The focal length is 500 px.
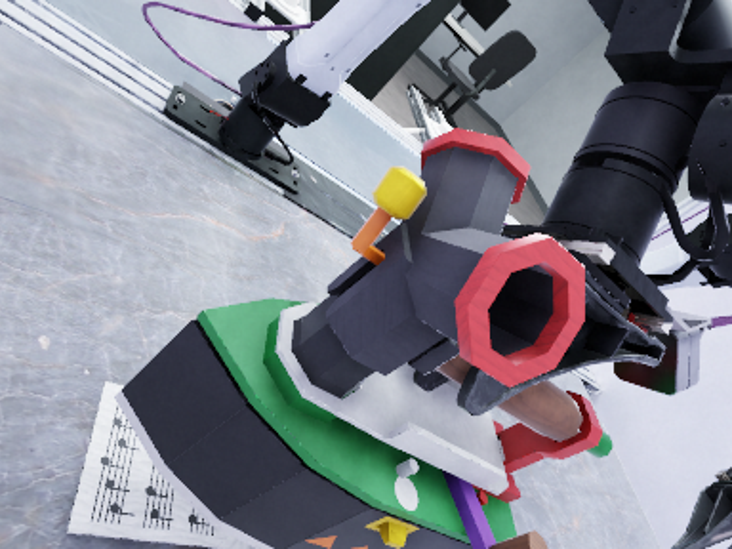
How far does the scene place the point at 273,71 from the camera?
1.859 ft

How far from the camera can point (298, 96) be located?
57.2cm

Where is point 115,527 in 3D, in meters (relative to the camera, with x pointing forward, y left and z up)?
(0.302, 0.153, -0.154)

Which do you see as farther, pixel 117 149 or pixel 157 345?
pixel 117 149

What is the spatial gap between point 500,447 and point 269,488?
15.5 centimetres

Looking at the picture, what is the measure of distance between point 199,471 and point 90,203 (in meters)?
0.299

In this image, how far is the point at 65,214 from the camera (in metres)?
0.416

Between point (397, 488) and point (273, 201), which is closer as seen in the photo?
point (397, 488)

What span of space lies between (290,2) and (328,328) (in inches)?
42.47

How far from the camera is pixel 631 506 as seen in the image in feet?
2.808

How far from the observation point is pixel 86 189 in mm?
447

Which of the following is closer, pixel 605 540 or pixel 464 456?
pixel 464 456

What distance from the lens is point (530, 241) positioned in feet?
0.523

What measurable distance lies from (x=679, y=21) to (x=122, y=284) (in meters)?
0.418

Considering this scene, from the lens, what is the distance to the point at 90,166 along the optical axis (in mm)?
467

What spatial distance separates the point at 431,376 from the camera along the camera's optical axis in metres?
0.265

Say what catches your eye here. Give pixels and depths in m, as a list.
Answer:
- green boat-shaped panel (366, 460): 0.247 m
- red upright bracket (521, 448): 0.308 m
- dark grey branching pipe (410, 298): 0.195 m
- black curved shell (180, 435): 0.247 m

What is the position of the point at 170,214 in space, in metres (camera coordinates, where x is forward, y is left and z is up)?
(0.504, 0.199, 0.061)
